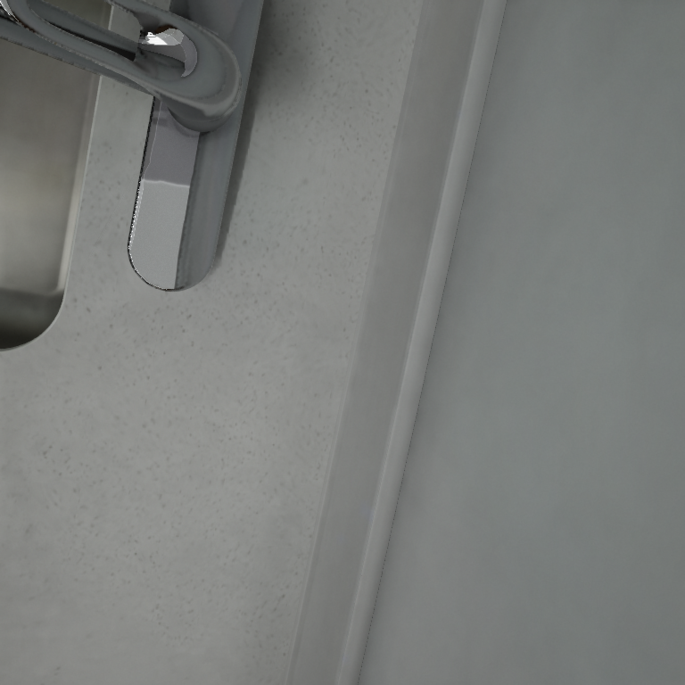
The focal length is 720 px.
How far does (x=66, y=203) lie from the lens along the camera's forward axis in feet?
1.97

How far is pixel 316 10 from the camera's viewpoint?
48.3 cm

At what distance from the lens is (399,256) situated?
474mm

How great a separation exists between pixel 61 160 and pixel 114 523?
301mm

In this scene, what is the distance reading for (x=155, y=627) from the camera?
20.45 inches

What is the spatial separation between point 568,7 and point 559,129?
0.06 meters

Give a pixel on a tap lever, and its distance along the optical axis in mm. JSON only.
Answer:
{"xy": [193, 53], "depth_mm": 370}

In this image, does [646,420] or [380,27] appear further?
[380,27]

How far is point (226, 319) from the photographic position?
0.50m

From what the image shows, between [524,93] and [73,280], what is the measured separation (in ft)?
0.99

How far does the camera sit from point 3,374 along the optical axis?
470 mm

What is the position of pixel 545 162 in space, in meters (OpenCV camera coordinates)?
(0.095, -0.084, 0.335)

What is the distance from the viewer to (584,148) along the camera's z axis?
1.000 ft

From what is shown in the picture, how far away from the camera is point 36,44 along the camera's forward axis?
1.188ft

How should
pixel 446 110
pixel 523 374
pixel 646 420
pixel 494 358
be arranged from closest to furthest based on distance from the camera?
pixel 646 420 < pixel 523 374 < pixel 494 358 < pixel 446 110

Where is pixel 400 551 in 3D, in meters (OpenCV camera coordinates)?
(0.034, 0.123, 0.422)

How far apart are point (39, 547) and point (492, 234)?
14.42 inches

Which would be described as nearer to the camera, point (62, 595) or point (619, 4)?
point (619, 4)
